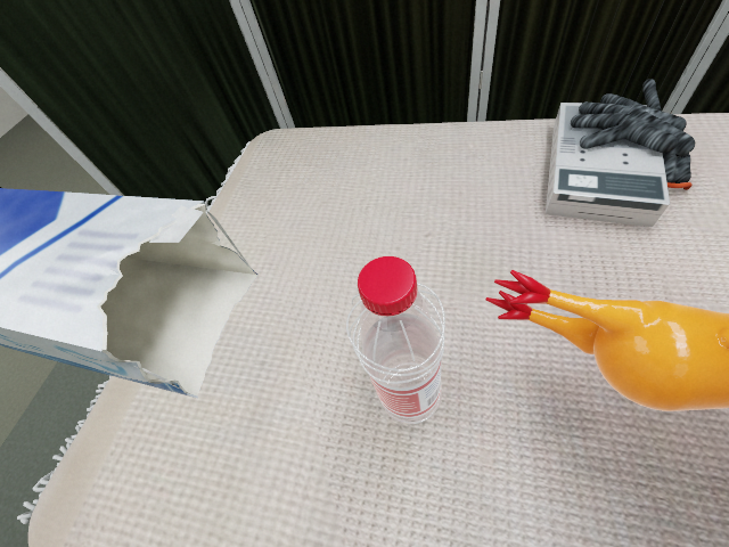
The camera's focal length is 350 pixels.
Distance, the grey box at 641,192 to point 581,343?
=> I get 26.9 cm.
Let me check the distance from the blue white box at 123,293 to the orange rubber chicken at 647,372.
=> About 30.2 cm, straight-line.
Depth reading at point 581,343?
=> 27.8 cm.
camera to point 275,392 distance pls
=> Roughly 40.2 cm.
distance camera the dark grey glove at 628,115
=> It's 47.1 cm away.
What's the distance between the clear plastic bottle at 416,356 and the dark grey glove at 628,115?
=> Around 48.1 cm.
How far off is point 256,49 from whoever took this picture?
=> About 96.9 cm from the camera.
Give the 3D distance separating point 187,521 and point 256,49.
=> Somewhere around 107.2 cm.
